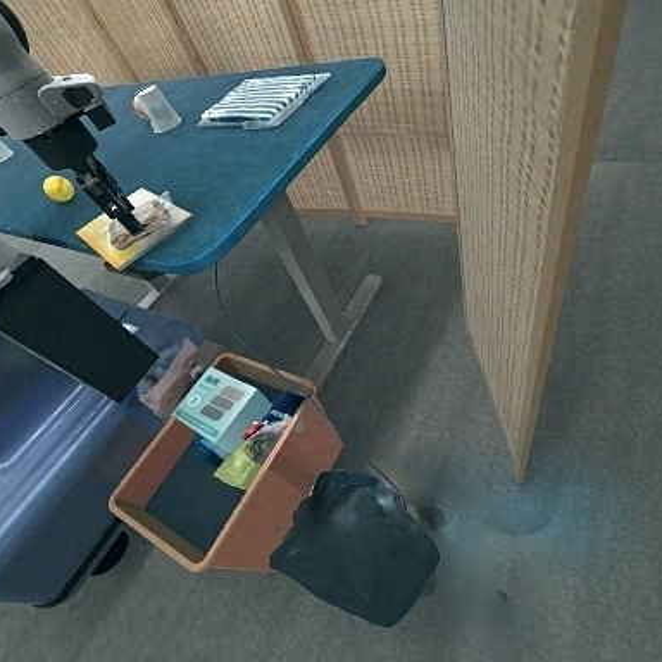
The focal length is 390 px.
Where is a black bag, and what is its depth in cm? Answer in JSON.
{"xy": [333, 549], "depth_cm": 73.3}
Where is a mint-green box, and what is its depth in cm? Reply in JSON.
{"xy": [219, 402], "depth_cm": 90.0}
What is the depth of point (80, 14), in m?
1.503
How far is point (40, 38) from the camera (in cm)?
158.9
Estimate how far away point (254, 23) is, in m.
1.229
